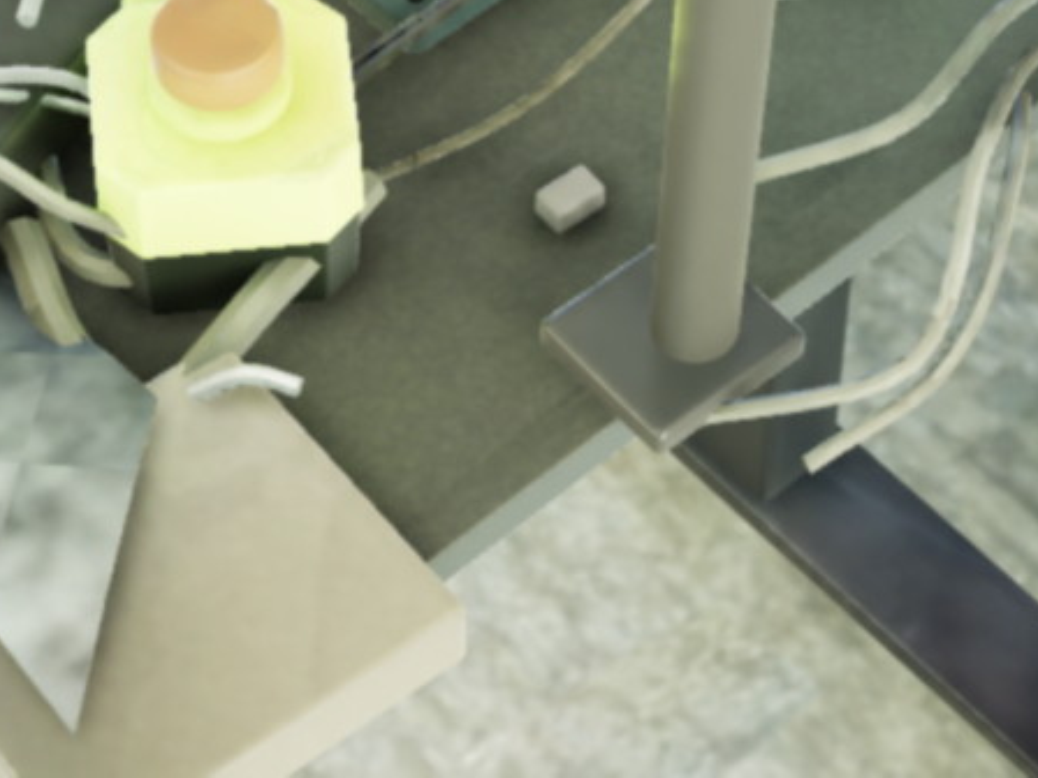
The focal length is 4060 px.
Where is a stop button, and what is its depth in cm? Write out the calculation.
Position in the image: (218, 186)
Edges: (95, 156), (358, 132)
Size in pixels = sqrt((358 - 95)**2 + (156 - 132)**2) = 264 px
True size ~ 7.7 cm
Depth = focal length * true size / size in pixels = 4060 * 7.7 / 264 = 118.4 cm
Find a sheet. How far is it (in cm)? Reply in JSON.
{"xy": [35, 503], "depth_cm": 116.5}
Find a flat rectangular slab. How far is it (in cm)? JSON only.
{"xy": [323, 607], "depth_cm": 114.7}
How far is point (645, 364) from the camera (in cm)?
121.4
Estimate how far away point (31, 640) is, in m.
1.136
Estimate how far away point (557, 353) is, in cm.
122.5
